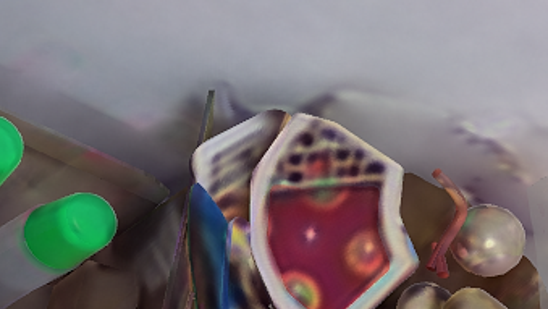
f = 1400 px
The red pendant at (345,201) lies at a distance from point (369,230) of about 15 millimeters.
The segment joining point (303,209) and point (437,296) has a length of 61 millimeters.
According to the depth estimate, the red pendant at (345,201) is 531 millimeters from the camera.
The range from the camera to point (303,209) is 531 millimeters.
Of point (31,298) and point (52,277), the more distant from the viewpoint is point (31,298).
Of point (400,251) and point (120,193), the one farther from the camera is point (120,193).
